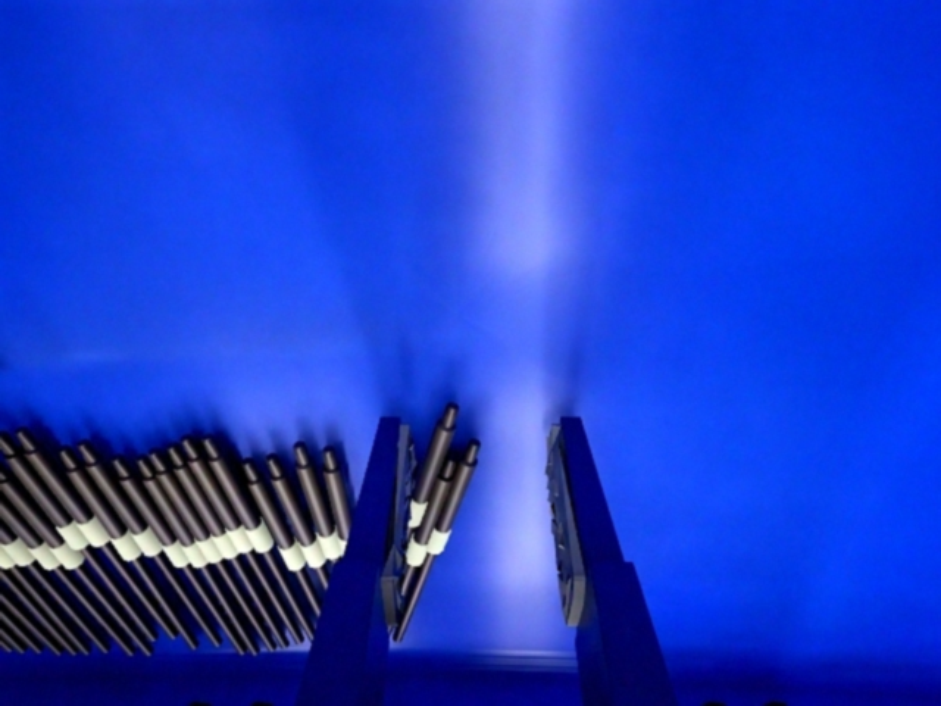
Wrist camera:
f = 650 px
- How much more forward travel do the fingers need to be level with point (674, 38)? Answer in mm.
- That'd be 10 millimeters.
- The distance from the gripper fingertips to point (550, 565) is what? Answer in mm.
- Close to 61 millimeters.
- aligned with point (674, 38) within 36 millimeters?
- no
- how far is point (427, 406) off the gripper centerline, left or right? Answer in mm.
- My estimate is 12 millimeters left.
- What distance along the pointing axis separates the jaws from point (427, 406)? Answer in mm.
- About 11 millimeters along the axis.
